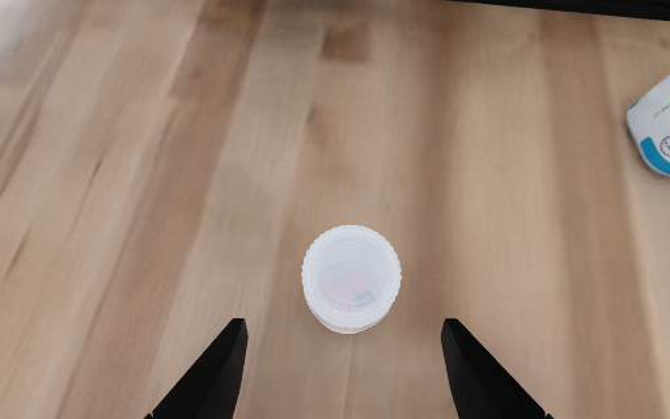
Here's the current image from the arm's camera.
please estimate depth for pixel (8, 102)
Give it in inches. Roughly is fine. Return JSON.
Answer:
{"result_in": 8}
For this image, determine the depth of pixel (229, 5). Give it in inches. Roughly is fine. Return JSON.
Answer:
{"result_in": 9}
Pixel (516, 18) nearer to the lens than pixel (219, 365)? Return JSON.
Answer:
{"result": false}
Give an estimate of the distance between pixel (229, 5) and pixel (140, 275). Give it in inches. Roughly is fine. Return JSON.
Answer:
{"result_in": 7}
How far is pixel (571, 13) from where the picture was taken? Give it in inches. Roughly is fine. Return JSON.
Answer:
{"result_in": 9}
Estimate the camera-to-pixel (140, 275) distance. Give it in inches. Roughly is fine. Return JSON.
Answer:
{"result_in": 7}
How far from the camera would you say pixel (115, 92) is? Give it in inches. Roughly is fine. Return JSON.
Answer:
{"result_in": 8}
